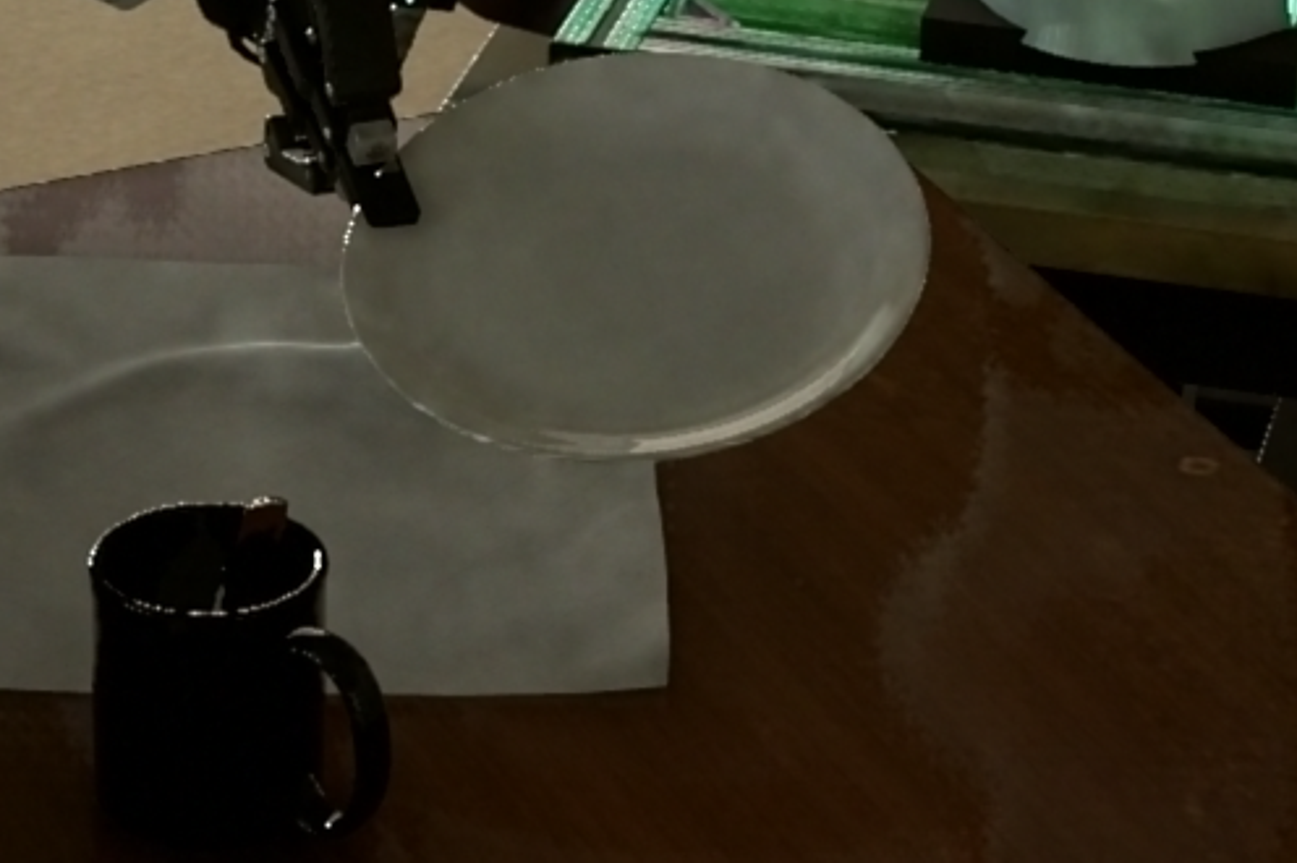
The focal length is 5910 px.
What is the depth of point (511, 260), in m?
2.23
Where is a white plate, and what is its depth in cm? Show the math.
Pixel: (550, 234)
Edges: (342, 257), (927, 257)
Apparent span = 927 - 342 = 585 px
Actual span ~ 22.0 cm
Distance = focal length * actual span / apparent span = 5910 * 22.0 / 585 = 222.3 cm
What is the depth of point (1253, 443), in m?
3.92
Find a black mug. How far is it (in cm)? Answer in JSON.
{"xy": [202, 733], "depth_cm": 201.1}
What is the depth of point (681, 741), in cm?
211.2
